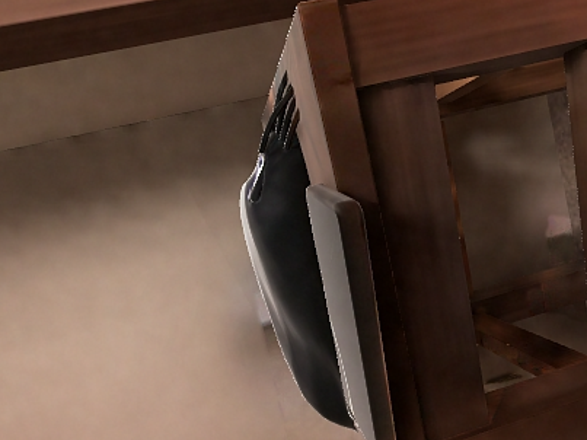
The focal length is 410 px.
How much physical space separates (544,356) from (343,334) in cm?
23.8

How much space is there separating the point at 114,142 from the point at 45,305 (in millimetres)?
221

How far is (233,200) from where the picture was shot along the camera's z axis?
0.542 meters

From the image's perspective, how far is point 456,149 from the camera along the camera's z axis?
58.6 centimetres

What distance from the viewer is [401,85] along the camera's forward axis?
0.244 metres

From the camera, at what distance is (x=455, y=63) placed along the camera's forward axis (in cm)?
24.2

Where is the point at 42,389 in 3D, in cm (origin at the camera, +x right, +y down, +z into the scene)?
(-31.6, 21.6, 49.6)

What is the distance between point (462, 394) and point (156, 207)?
41.8cm

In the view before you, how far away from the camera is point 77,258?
1.684ft

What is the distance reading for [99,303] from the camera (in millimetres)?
512

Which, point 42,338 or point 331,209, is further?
point 42,338

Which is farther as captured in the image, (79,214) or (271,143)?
(79,214)

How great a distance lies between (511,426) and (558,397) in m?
0.046

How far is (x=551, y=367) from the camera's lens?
0.341 m

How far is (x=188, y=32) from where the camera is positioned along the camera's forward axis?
312mm

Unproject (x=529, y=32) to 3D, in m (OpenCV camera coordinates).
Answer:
(0.138, -0.107, 0.249)

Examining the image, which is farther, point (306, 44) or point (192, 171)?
point (192, 171)

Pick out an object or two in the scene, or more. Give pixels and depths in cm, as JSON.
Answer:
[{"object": "phone", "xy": [344, 287], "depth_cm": 21.4}]
